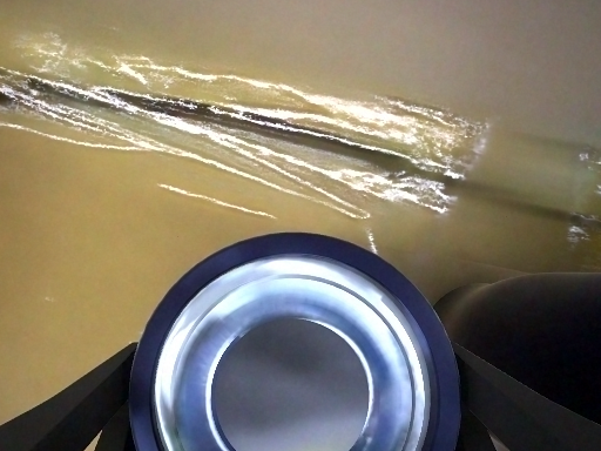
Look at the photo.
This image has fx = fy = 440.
est. distance the silvery round disc located at 249,378 to the spot at 188,395 = 1.3 centimetres
range to the silvery round disc located at 249,378 = 9.1 centimetres
depth order the spot at 188,395 vs the spot at 473,330 - farther = The spot at 473,330
